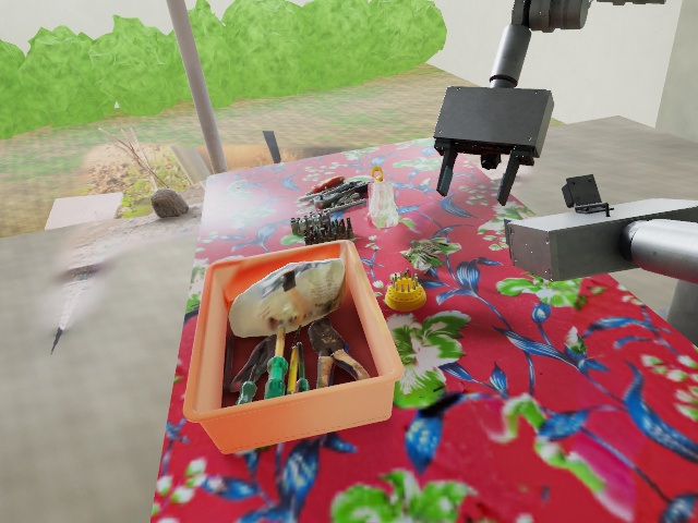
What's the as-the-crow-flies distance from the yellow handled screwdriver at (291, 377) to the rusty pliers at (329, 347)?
57 mm
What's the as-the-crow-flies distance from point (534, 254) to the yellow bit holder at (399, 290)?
251 mm
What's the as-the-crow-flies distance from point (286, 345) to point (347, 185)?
496 mm
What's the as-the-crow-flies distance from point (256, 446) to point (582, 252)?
352 mm
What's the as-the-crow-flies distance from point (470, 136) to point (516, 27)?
173 mm
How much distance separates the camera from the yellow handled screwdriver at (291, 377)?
546 mm
